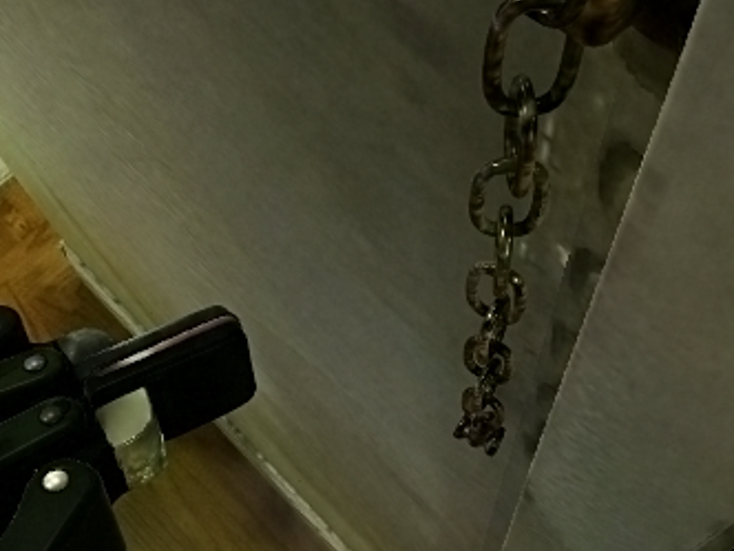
Please tell me the depth of the point at x=63, y=523 as seen from the camera. [inches] Number only.
=> 7.0
Please tell me the depth of the door chain at x=551, y=14 as seen from the camera. [inches] Number only.
=> 5.0
Please tell me the depth of the point at x=177, y=25 as seen from the camera. [inches] Number only.
=> 11.7
Please tell me the depth of the point at x=438, y=401 as seen from the camera. [inches] Number only.
=> 14.2
Please tell me the depth of the point at x=715, y=204 as seen from the camera. [inches] Number only.
=> 4.8
Please tell me the depth of the point at x=401, y=45 as seen from the camera. [inches] Number only.
=> 7.7
